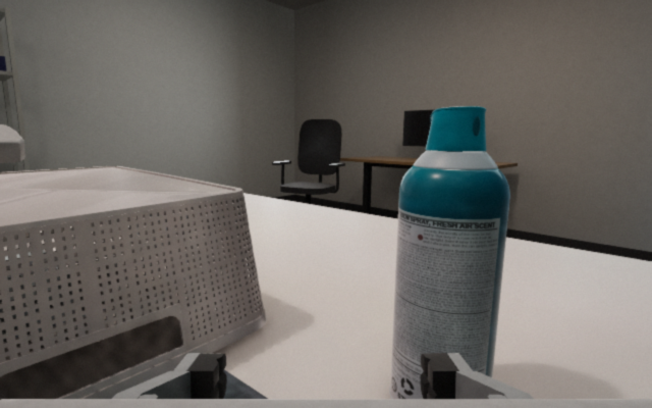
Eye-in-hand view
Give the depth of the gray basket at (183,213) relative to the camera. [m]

Roughly 0.286 meters from the viewpoint.

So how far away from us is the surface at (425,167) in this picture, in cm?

22.0 centimeters.

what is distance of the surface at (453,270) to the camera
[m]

0.211 meters or so.

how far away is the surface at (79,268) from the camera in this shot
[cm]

Maybe 23.5 centimeters.

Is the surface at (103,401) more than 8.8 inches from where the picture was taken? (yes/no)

no

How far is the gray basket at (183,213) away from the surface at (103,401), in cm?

I get 19.5 centimeters.

